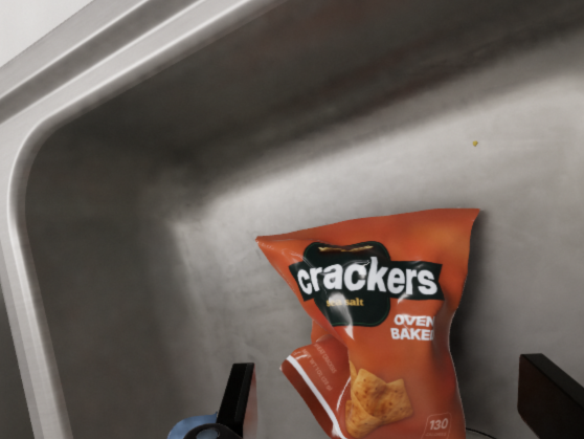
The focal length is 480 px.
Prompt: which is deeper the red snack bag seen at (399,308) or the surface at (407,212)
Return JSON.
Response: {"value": "surface at (407,212)"}

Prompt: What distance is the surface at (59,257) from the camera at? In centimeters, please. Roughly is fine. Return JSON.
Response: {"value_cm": 30}

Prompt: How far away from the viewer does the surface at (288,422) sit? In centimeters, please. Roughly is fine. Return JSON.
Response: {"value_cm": 34}

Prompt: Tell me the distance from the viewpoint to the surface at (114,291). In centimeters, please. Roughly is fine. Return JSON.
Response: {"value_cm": 32}

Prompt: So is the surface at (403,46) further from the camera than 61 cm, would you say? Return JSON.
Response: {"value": false}

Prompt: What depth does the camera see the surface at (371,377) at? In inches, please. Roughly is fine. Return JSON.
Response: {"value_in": 10}

